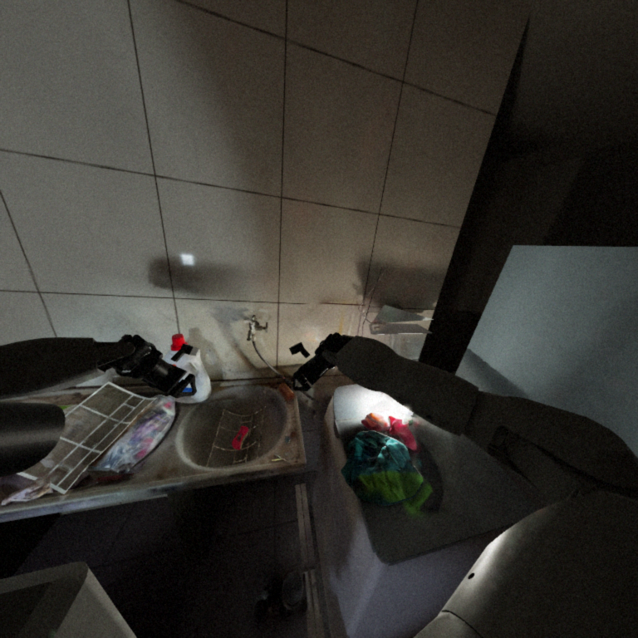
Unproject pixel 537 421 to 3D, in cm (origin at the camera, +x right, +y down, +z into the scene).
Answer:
(30.9, 14.5, 27.2)

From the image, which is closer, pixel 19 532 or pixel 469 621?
pixel 469 621

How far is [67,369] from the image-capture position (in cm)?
35.1

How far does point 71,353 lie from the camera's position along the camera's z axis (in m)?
0.359

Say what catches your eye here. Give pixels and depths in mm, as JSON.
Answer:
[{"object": "white filter", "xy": [90, 421], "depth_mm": 715}, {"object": "orange pink cloth", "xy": [370, 421], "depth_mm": 830}, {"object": "teal green cloth", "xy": [374, 461], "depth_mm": 674}, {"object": "pink-red cloth", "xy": [401, 431], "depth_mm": 798}]

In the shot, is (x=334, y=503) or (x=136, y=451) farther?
(x=334, y=503)

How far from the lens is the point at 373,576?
54.1 centimetres

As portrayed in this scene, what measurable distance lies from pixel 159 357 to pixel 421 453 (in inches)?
38.17

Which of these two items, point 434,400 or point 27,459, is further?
point 434,400

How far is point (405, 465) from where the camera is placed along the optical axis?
2.233 feet

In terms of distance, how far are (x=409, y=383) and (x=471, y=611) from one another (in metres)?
0.257

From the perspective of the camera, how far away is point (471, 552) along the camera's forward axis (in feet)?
2.056

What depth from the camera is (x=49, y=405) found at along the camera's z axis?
9.9 centimetres

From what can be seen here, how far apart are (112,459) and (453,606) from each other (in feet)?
3.196

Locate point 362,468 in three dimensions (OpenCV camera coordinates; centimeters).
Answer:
(14.6, 50.3, 64.6)

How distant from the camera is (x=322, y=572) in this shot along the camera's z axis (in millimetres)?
1045

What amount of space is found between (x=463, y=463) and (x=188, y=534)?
1345 mm

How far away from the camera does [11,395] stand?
1.032 feet
